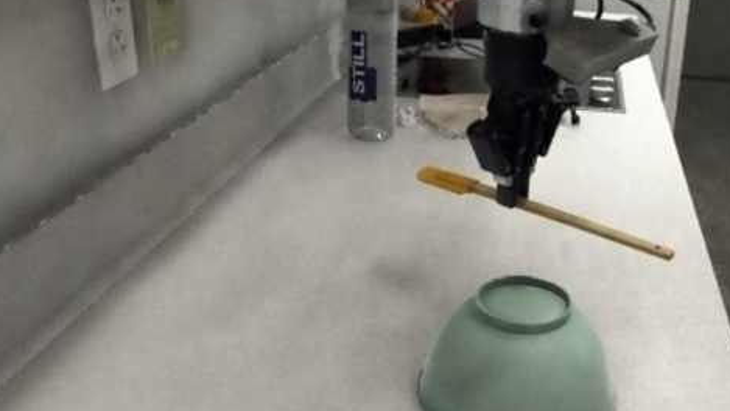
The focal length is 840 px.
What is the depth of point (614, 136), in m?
1.350
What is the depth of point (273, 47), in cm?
130.3
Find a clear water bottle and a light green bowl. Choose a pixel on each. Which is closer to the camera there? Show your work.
Clear water bottle: pixel (374, 123), depth ≈ 124.6 cm
Light green bowl: pixel (492, 361), depth ≈ 62.9 cm
Compare the depths: 62.9 < 124.6
Closer to the camera: light green bowl
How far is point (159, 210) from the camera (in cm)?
93.9
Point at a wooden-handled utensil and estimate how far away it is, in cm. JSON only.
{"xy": [553, 214], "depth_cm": 80.8}
